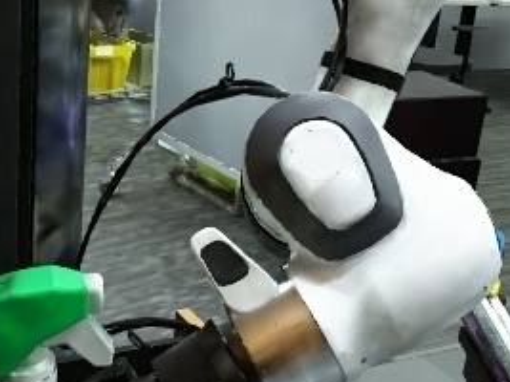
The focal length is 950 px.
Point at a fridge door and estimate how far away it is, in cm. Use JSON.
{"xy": [60, 44], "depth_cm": 109.0}
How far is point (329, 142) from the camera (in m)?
0.587
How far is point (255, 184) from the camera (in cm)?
60.1
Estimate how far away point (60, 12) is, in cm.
107.7
